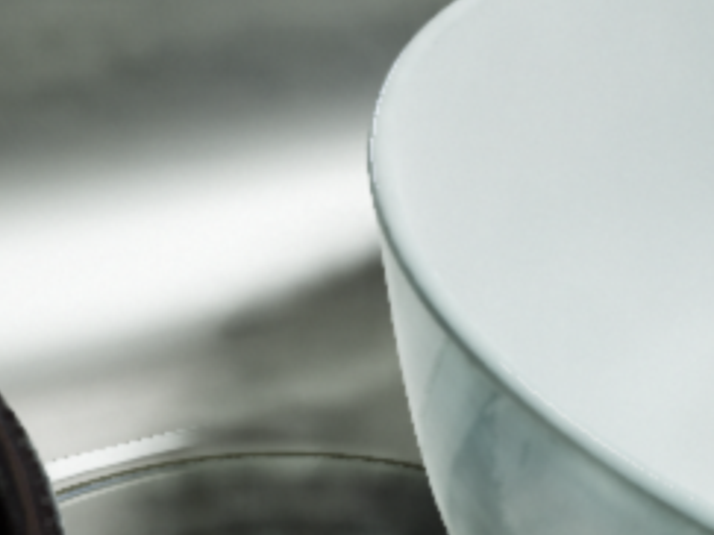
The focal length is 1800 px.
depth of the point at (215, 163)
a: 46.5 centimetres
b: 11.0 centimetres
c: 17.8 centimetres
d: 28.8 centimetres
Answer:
d
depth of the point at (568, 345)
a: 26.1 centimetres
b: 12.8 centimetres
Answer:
a
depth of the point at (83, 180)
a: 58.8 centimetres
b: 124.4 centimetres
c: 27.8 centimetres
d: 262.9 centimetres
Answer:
c
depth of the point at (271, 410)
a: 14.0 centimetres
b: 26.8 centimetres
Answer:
b
